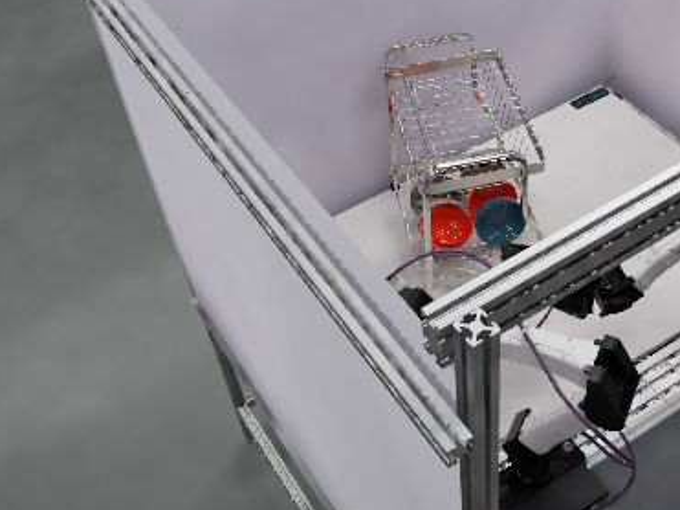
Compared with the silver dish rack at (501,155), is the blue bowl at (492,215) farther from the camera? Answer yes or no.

yes

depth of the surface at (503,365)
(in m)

2.03 meters

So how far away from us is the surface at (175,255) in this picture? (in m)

3.39 meters

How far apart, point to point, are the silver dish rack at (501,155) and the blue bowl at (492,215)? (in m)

0.37 meters

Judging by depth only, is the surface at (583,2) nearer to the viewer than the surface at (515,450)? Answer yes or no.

no

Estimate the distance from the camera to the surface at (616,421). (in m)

1.52 meters

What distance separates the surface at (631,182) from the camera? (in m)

2.32 meters

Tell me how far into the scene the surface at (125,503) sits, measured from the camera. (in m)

2.80 meters

